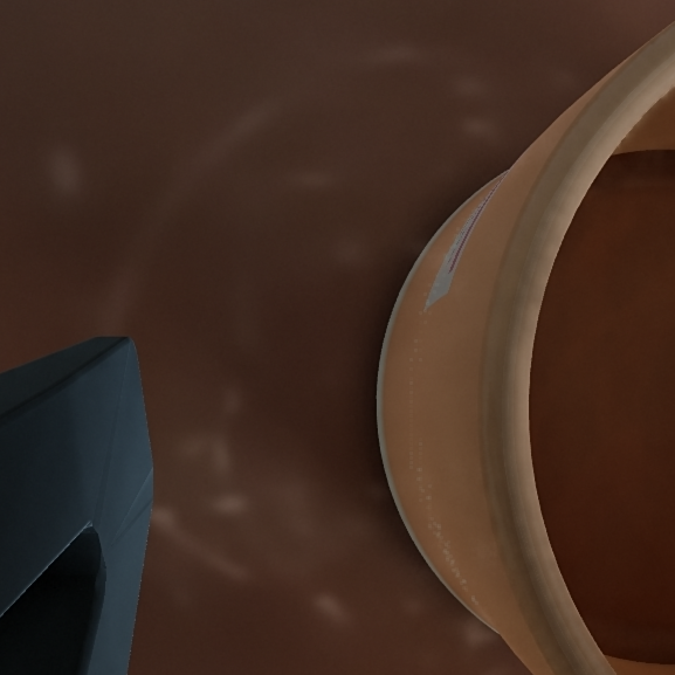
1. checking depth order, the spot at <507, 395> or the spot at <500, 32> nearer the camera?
the spot at <507, 395>
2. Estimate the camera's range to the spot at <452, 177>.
~18.4 centimeters
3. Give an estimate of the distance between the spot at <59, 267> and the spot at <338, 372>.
~5.6 centimeters
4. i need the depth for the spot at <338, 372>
~18.3 centimeters
